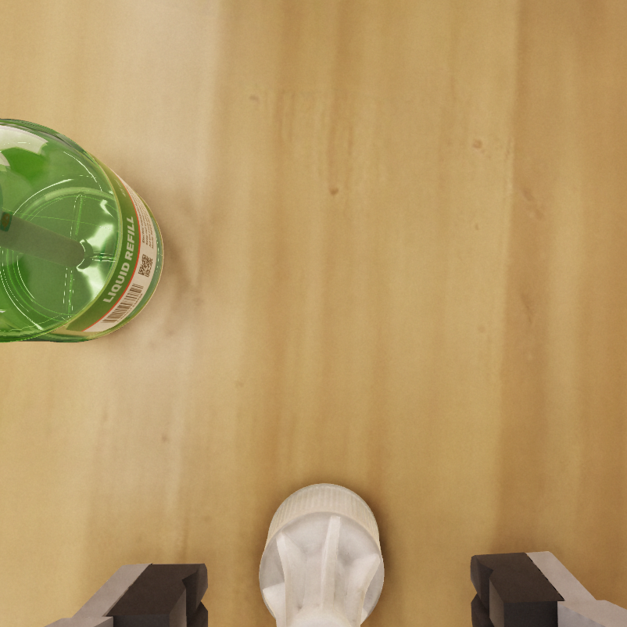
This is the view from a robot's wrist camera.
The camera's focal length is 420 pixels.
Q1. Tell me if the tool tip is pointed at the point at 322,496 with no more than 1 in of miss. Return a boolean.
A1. true

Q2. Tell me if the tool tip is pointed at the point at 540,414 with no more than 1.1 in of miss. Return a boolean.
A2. false

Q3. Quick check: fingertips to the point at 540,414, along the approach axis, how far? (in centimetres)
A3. About 2.9 cm.

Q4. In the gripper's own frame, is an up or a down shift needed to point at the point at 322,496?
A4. Up.

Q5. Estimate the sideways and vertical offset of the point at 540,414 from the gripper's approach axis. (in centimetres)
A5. Right by 5.4 cm, then up by 2.8 cm.

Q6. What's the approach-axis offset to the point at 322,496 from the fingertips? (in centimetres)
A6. Approx. 2.0 cm.

